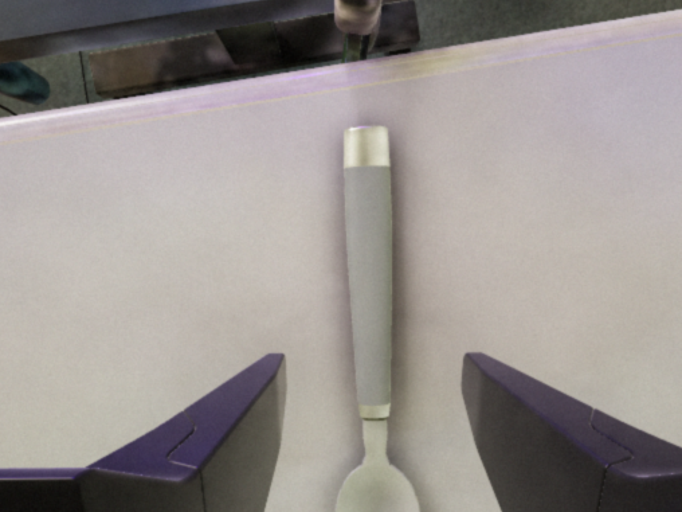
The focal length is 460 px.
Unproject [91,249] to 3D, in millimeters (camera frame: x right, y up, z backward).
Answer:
(-84, 2, -157)

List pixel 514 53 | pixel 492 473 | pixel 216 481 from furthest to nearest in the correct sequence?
pixel 514 53 → pixel 492 473 → pixel 216 481

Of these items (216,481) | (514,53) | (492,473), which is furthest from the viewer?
(514,53)

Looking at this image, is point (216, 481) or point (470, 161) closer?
point (216, 481)

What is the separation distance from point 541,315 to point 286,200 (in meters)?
0.097

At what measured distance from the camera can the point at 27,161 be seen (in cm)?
15.6

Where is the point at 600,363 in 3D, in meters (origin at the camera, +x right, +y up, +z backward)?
(0.092, -0.038, -0.162)

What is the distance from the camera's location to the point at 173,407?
160 mm

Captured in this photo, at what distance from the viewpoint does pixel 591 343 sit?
0.530 ft

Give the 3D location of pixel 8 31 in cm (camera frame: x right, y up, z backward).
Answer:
(-12.5, 8.4, -17.8)

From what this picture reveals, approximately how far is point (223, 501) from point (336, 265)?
9.9 cm

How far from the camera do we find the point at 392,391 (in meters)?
0.161

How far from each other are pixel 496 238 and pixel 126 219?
0.411 ft

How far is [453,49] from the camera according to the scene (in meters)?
0.157

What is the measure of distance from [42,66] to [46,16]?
88.4 centimetres

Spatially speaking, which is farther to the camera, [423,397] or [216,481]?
[423,397]

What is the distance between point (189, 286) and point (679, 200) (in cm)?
17.1

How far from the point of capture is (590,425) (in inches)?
2.74

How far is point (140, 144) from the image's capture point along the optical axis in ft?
0.511

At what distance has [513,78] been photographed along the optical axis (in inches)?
6.18

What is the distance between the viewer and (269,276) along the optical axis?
0.159 m

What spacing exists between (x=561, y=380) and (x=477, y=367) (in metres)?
0.083

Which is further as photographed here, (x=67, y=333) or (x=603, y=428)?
(x=67, y=333)
